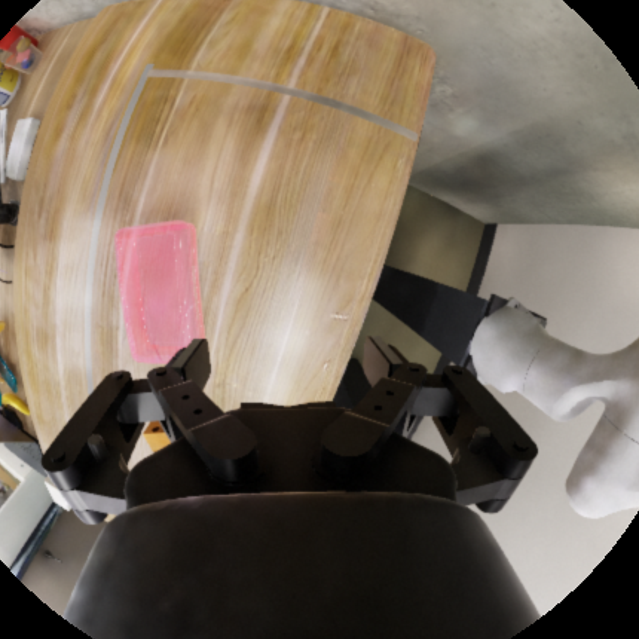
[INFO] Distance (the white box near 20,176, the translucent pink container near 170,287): 524 mm
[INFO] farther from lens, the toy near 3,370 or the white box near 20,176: The toy
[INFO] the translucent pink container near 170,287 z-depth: 324 mm
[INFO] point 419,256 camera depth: 1304 mm
